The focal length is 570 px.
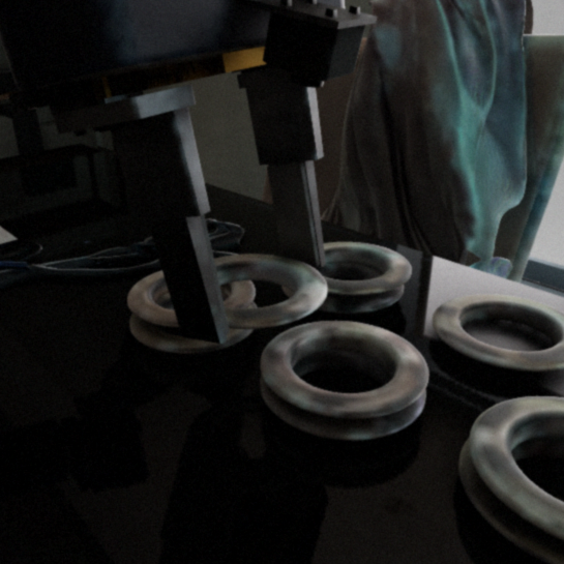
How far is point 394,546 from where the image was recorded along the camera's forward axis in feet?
0.586

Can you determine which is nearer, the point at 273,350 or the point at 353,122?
the point at 273,350

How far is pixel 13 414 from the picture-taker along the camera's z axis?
0.749 ft

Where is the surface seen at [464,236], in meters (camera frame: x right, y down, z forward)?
(0.192, -0.050, 0.644)

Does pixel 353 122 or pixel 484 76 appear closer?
pixel 484 76

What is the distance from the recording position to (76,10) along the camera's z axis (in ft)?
0.449

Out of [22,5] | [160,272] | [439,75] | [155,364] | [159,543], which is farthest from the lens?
[439,75]

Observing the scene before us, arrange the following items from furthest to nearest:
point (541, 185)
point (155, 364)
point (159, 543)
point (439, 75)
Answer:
point (541, 185) → point (439, 75) → point (155, 364) → point (159, 543)

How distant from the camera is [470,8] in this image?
0.728 metres

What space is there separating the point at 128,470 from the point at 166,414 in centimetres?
3.2

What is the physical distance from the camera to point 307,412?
8.60 inches

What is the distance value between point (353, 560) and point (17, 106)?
16.5 cm

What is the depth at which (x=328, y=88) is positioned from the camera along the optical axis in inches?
36.09

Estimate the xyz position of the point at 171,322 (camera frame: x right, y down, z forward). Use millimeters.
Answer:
(-52, 19, 262)

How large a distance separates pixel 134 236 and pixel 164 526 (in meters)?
0.262

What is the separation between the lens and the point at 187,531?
0.180 meters

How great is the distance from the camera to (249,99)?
249 millimetres

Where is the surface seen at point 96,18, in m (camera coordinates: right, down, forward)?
(-0.047, -0.067, 0.139)

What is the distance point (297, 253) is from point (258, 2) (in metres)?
0.116

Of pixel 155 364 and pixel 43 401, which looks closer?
pixel 43 401

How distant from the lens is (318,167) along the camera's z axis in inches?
36.90

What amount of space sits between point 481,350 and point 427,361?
0.075ft

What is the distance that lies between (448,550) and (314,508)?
4.1cm
